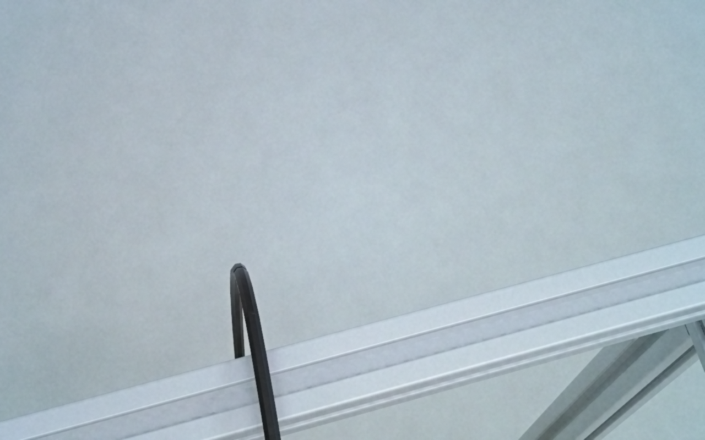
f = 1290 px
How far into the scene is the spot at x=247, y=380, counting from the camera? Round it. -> Approx. 34 centimeters
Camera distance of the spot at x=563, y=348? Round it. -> Approx. 36 centimeters
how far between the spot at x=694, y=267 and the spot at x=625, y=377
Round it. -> Approx. 10 centimeters
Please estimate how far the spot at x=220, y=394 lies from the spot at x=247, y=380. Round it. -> Approx. 1 centimeter
